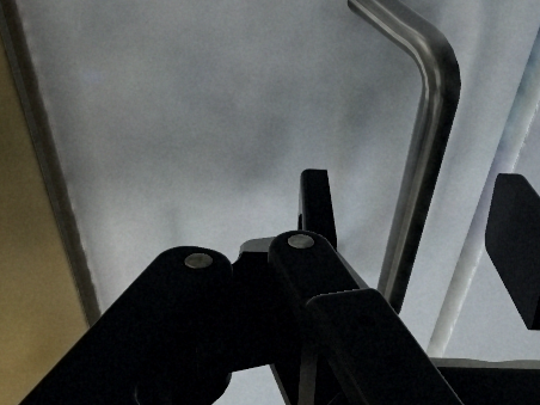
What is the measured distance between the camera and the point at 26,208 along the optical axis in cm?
14.2

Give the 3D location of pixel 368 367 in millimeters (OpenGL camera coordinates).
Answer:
(13, -22, -87)

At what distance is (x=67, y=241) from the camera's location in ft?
2.051

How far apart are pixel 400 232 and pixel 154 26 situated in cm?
8.2

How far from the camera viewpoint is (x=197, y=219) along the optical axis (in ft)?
0.589

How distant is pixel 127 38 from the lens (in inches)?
5.23

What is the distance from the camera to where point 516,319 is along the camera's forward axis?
1.233ft

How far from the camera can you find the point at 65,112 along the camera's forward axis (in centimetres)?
13.6

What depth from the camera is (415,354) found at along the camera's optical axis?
0.295 ft

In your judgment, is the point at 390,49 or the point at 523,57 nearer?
the point at 390,49

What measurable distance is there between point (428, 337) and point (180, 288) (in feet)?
0.817

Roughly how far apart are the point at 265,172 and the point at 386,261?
4.2 centimetres

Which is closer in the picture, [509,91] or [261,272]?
[261,272]

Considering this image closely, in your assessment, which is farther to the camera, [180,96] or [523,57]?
[523,57]

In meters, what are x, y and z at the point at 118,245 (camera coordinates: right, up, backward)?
(-0.037, -0.011, -0.170)

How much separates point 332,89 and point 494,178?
0.113 m

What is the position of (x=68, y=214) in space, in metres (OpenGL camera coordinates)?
(-0.048, -0.003, -0.163)

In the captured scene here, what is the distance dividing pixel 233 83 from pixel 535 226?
0.243 ft

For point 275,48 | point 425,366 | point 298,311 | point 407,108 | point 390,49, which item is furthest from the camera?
point 407,108

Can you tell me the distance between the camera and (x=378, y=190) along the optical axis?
0.719 feet

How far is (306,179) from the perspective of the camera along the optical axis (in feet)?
0.515

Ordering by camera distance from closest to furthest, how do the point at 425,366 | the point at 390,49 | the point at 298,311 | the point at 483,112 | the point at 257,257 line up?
the point at 425,366 < the point at 298,311 < the point at 257,257 < the point at 390,49 < the point at 483,112

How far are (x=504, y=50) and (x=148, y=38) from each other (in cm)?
12.2
